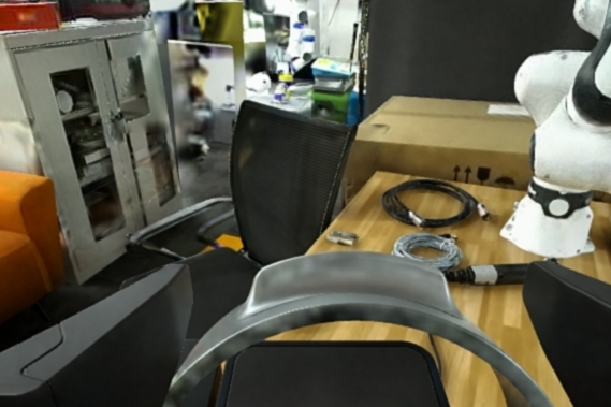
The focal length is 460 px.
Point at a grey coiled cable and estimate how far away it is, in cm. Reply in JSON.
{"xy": [410, 238], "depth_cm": 100.1}
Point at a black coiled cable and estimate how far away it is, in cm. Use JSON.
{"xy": [417, 219], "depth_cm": 106.4}
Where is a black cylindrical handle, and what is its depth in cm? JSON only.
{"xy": [479, 277], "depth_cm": 85.3}
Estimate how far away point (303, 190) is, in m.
1.186
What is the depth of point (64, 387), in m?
0.063
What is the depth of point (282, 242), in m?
1.314
